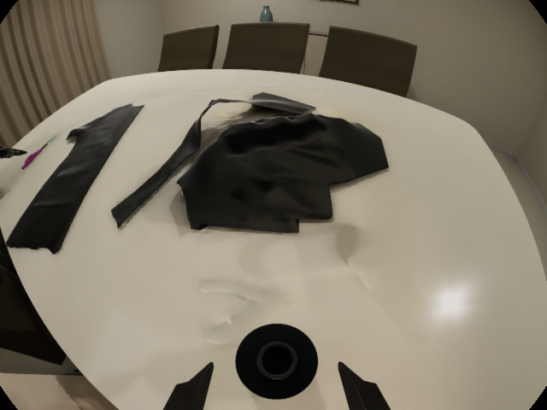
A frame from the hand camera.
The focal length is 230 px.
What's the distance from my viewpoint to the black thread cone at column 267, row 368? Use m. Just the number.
0.107
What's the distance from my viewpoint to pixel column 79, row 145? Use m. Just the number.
0.491
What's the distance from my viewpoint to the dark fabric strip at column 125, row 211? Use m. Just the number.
0.319
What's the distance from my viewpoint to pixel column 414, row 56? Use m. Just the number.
0.795
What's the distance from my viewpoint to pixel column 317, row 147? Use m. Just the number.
0.387
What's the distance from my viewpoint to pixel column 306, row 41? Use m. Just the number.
0.964
